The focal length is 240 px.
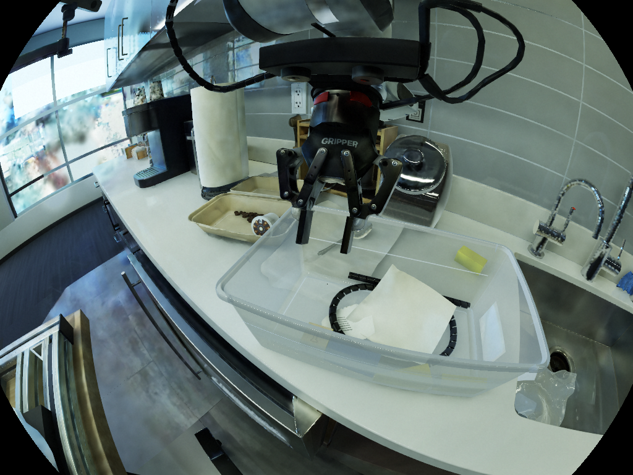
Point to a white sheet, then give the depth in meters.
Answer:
(402, 299), 0.322 meters

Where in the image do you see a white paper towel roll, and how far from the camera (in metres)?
(217,111), 0.505 metres

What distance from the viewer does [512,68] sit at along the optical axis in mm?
102

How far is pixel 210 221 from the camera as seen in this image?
526 mm

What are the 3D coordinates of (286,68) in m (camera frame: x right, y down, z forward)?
(-0.026, -0.145, 0.169)

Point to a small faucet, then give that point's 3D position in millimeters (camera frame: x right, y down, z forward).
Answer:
(544,229), at (544, -18, 389)

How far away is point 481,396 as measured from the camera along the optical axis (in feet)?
0.657

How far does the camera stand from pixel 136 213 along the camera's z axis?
589 mm

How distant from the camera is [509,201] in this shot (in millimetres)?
478

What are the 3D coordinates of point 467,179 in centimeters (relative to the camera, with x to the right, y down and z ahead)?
(40.0, -15.3, 53.8)

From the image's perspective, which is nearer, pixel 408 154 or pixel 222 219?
pixel 408 154

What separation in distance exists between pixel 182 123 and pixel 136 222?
1.551 feet

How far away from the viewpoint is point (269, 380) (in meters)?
0.284

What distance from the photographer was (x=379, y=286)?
339 millimetres

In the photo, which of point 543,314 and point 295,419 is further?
point 543,314

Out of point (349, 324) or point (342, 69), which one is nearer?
point (342, 69)

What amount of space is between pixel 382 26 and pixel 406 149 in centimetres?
28.4

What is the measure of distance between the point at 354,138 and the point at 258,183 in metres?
0.517

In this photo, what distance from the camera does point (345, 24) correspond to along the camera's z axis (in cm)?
18.0

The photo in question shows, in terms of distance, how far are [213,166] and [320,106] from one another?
0.460m
